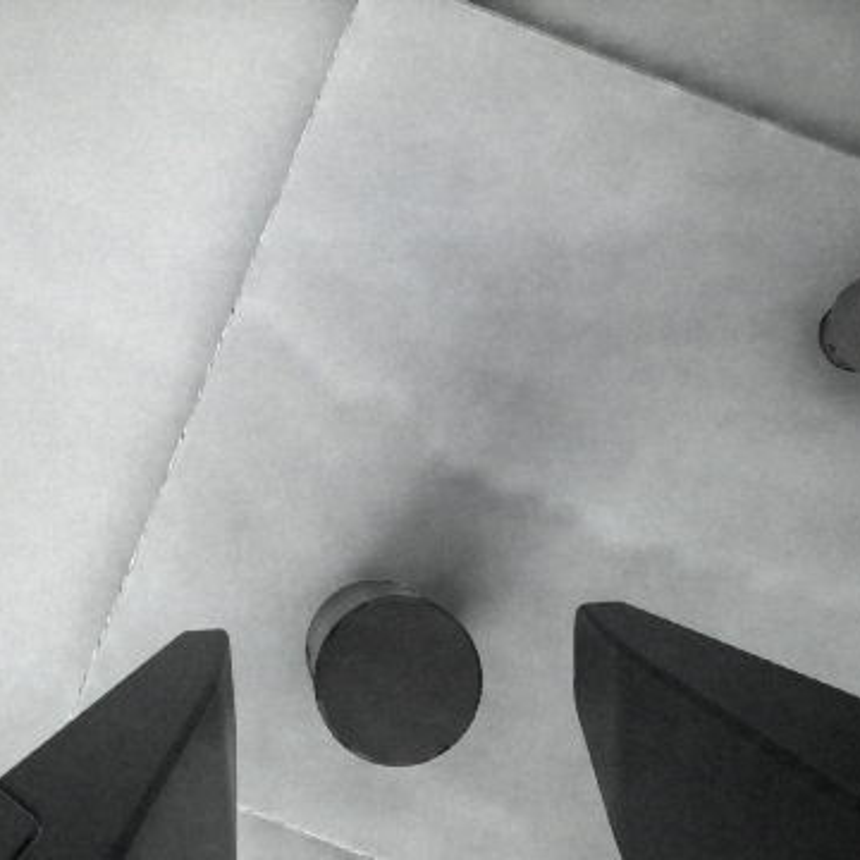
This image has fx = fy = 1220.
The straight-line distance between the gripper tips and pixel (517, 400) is 2 inches.
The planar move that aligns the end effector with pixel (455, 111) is 1 inch right and 2 inches up.
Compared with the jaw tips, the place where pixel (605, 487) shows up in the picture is higher.
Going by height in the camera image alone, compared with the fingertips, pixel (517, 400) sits higher.
